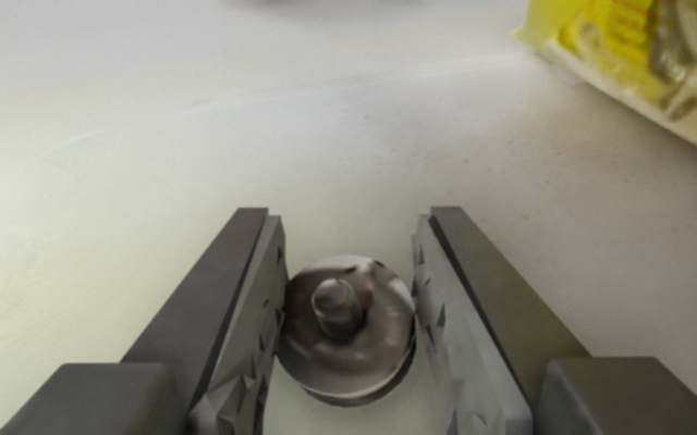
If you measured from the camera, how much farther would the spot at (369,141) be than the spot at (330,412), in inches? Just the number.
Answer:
2.3
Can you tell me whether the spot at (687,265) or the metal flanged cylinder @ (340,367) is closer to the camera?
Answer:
metal flanged cylinder @ (340,367)
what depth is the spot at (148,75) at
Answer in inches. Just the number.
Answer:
6.5
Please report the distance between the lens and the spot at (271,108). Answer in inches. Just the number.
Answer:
5.9
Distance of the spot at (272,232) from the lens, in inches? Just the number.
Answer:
2.4
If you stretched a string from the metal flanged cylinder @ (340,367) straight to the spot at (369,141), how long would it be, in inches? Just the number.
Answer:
3.5
